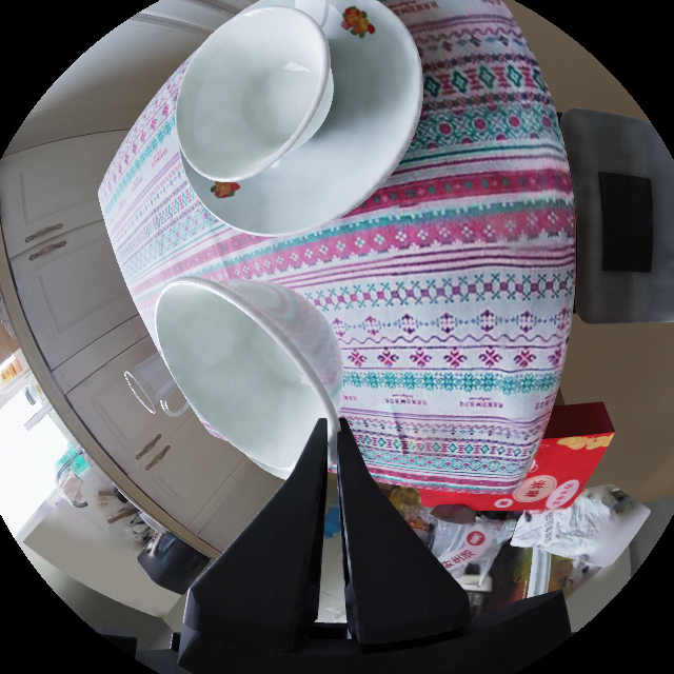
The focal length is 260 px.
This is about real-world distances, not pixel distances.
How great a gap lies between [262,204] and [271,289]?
9.9 cm

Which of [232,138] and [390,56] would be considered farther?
[232,138]

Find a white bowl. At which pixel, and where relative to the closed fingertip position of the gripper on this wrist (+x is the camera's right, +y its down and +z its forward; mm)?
(262, 336), offset (-42, -35, 50)

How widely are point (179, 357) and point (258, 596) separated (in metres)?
0.130

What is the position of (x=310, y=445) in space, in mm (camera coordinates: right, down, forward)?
(-8, 33, 75)

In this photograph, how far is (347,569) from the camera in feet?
0.208

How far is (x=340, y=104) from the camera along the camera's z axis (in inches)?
4.48

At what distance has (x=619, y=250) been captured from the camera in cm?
27.6

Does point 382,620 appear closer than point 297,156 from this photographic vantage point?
Yes

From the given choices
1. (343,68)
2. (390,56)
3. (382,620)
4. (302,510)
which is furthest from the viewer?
(343,68)

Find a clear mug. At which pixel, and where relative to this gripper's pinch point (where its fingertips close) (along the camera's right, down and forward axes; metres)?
(140, 377), offset (-0.275, 0.022, 0.196)

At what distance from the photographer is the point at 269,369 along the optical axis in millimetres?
158

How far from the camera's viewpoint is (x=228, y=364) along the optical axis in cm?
15.0

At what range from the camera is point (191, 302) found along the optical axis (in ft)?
0.356

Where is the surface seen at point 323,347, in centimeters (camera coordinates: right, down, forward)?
(-0.5, 0.4, 9.5)

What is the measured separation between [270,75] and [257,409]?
0.220 metres

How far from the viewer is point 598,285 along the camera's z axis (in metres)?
0.339

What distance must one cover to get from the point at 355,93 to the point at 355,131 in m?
0.026

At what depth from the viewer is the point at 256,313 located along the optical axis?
0.234 feet
